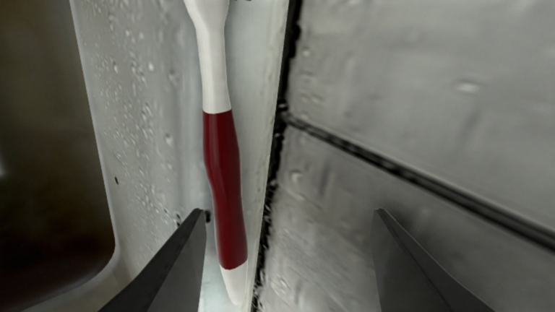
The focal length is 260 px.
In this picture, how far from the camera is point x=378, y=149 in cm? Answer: 8.5 centimeters
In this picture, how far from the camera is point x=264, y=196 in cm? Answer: 13.1 centimeters
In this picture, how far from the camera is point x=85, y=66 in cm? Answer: 20.5 centimeters
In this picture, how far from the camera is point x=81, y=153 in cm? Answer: 23.6 centimeters
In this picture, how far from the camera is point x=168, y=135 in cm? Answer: 10.0 centimeters
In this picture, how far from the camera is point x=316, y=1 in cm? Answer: 9.2 centimeters
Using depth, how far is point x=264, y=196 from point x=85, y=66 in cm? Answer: 18.9 centimeters
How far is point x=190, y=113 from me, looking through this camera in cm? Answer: 8.9 centimeters
